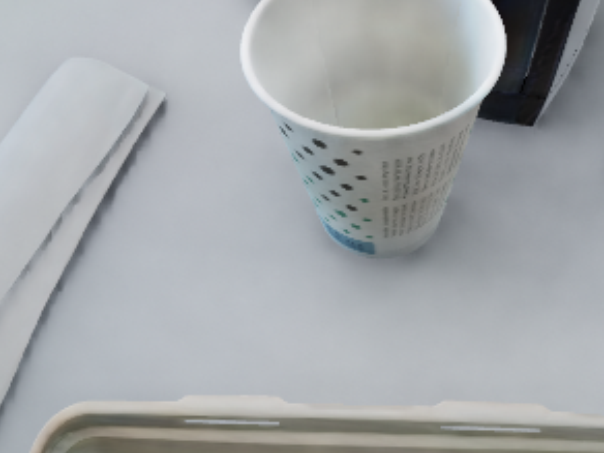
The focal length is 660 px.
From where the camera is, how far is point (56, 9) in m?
0.427

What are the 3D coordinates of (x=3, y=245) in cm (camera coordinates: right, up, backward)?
(-15.2, -0.6, -31.4)

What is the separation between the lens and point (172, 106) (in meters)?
0.365

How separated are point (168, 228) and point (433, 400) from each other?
15.3 centimetres

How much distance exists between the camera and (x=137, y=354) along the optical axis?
0.297 meters

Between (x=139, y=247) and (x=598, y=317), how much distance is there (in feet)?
0.727

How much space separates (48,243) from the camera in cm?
32.0

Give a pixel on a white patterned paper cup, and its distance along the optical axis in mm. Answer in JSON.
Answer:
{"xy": [391, 89], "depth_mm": 293}

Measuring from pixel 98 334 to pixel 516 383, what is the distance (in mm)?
194

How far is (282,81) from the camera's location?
257 mm

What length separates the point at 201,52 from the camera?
38.3 cm

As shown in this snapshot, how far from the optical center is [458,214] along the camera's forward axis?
309mm

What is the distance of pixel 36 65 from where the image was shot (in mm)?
402

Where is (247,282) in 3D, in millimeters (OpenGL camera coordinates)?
(-26, -26, -307)

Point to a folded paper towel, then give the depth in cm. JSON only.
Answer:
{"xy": [40, 176], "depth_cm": 32.9}

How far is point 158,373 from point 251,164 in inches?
4.53
